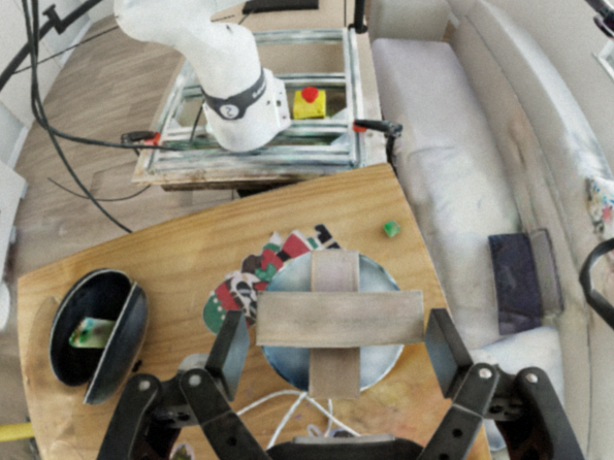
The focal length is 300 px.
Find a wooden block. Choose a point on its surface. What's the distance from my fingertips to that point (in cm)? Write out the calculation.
Where the fingertips would meet: pixel (336, 309), depth ~ 14.3 cm
Wooden block: pixel (282, 324), depth ~ 12.5 cm
Forward = object depth - fingertip depth = 12.5 - 14.3 = -1.8 cm
Right of the fingertips ~ -2.4 cm
Down from the fingertips ~ 0.2 cm
Distance = sqrt(forward**2 + right**2 + down**2) = sqrt((-1.8)**2 + (-2.4)**2 + 0.2**2) = 3.0 cm
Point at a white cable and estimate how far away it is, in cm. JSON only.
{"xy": [286, 418], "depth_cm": 18.0}
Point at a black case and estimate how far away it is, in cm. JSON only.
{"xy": [100, 365], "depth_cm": 20.7}
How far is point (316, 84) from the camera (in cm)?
66.9
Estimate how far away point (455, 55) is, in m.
1.293
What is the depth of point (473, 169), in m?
1.024
